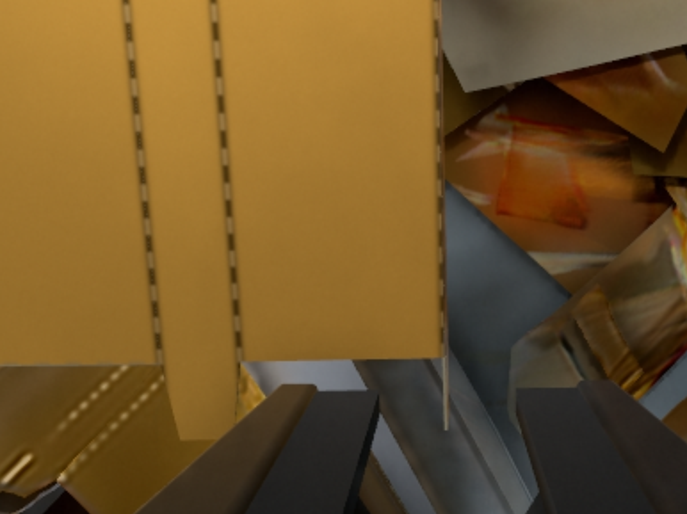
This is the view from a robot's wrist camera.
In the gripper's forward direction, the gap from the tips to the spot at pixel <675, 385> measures 18 centimeters.
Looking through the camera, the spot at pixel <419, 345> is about 12 centimeters away.
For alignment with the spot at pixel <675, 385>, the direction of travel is right.
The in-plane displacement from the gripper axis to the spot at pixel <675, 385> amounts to 8 centimeters right and 3 centimeters down.
